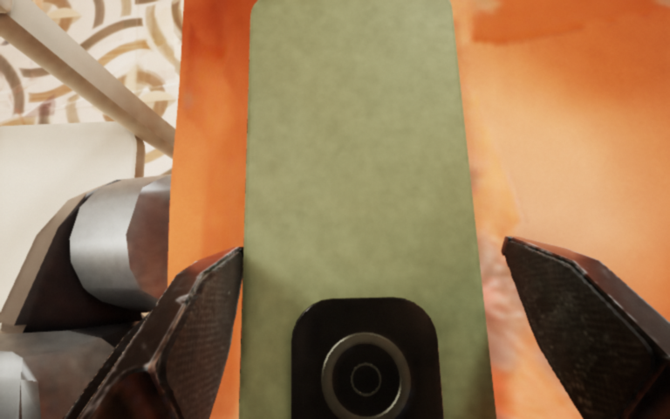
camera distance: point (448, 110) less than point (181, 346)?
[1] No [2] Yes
1
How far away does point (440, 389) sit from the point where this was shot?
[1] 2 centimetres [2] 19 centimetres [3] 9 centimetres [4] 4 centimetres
3
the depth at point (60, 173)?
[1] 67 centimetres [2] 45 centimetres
2
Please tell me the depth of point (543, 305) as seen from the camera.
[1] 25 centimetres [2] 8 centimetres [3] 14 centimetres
2
